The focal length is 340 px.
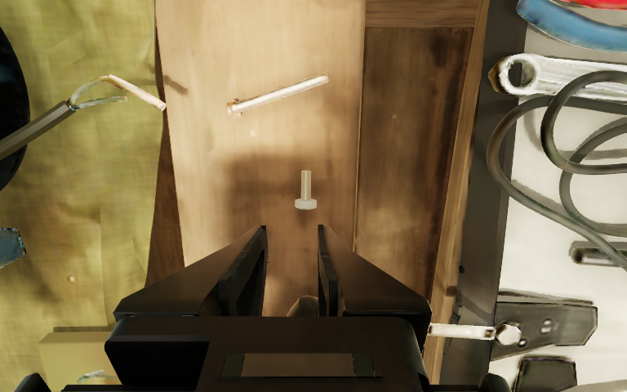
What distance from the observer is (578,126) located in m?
0.156

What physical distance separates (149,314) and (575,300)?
0.208m

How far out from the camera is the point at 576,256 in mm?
168

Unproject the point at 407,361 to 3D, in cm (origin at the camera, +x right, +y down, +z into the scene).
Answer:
(1.9, 3.4, 6.9)

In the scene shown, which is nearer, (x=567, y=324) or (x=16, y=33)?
(x=16, y=33)

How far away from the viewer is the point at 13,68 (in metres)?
0.146

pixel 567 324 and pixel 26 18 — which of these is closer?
pixel 26 18

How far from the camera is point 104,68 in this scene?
0.552 ft

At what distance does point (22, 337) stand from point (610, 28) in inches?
12.90

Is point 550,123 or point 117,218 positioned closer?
point 550,123

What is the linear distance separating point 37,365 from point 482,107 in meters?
0.290

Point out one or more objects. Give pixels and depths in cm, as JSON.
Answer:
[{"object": "short bolt", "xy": [304, 205], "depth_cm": 16.8}, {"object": "cable", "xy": [549, 121], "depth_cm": 13.5}, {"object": "long screw", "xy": [248, 103], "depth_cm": 15.8}]

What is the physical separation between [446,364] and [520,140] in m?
0.136

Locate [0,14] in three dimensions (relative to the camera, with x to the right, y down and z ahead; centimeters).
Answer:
(-14.0, -8.1, 15.1)

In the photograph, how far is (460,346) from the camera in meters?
0.192

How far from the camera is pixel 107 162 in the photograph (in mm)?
182

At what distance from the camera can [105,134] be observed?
7.03 inches

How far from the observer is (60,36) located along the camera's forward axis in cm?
15.7
